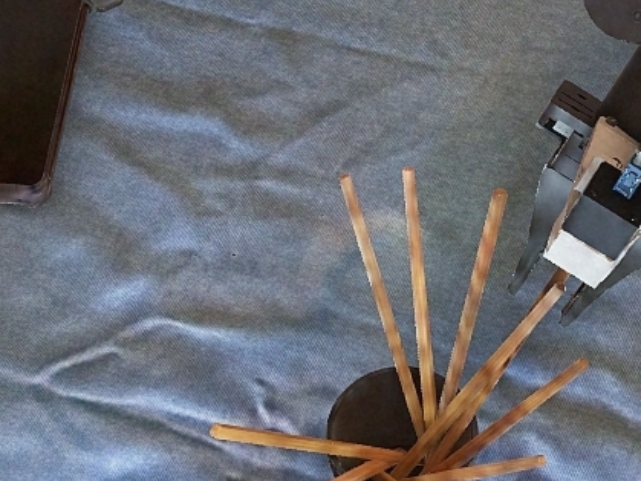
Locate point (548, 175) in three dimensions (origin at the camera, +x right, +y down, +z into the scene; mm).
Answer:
(110, -31, 1200)

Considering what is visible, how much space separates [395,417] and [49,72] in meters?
0.339

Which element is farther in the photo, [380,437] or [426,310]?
[380,437]

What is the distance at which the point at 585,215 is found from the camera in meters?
1.119

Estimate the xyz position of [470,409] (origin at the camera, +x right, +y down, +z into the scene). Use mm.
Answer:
(79, 89, 1298)

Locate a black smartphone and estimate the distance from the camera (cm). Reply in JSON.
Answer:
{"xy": [35, 74], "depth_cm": 154.5}

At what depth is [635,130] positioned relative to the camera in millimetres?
1190

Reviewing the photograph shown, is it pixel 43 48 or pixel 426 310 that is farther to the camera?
pixel 43 48

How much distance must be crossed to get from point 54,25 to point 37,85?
46 millimetres

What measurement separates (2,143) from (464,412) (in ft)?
1.249

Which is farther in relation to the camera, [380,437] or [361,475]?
[380,437]

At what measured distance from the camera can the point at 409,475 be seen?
139.9 cm

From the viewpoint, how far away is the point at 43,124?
1.525 m

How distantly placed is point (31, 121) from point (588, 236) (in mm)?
507

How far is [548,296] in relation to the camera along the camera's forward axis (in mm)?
1215

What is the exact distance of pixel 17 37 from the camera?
156.1 centimetres

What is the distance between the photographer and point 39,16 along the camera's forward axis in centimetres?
156.8

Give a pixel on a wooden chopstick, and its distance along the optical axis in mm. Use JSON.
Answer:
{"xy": [424, 441], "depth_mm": 1323}

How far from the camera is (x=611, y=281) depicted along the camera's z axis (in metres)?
1.216
